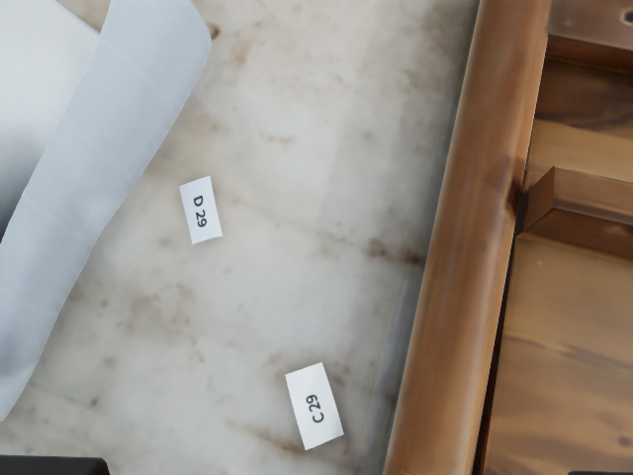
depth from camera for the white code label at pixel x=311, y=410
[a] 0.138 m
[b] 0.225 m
[b] 0.225 m
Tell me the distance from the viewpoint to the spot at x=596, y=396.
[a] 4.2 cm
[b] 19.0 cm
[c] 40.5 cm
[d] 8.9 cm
[b] 19.0 cm
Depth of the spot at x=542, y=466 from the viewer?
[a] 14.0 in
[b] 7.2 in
[b] 7.2 in
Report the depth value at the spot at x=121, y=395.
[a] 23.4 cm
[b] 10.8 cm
[a] 23.4 cm
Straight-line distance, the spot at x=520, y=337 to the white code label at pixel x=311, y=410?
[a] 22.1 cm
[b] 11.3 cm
[b] 11.3 cm
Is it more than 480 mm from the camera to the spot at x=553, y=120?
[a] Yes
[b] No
[b] No
